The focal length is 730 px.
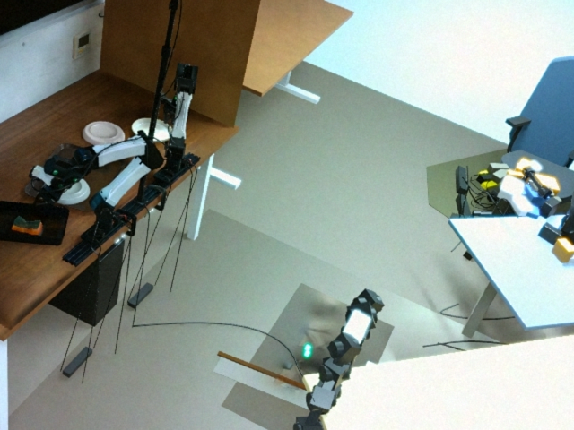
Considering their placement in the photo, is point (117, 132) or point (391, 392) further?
point (117, 132)

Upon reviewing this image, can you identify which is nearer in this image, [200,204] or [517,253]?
[517,253]

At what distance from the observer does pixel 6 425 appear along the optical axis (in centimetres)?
277.5

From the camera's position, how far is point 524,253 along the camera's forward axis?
10.889ft

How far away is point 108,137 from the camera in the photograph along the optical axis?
325.2 centimetres

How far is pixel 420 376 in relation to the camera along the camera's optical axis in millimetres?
2595

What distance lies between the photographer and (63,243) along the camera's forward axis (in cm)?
270.1

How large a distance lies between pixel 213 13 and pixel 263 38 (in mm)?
1215

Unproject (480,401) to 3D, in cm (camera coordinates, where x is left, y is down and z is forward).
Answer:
(-68.6, 66.4, 256.6)

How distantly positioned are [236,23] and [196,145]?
0.586 meters

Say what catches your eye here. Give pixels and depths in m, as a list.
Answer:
- black container (5,210): 2.760 m

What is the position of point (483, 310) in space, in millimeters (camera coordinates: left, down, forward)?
(-1025, 497, 3765)

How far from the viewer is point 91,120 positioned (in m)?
3.366

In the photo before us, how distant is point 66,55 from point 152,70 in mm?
411

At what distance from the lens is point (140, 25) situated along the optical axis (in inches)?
138.26

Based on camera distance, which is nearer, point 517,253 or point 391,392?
point 391,392

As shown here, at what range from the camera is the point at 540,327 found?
295.9cm

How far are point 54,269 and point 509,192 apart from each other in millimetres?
2213
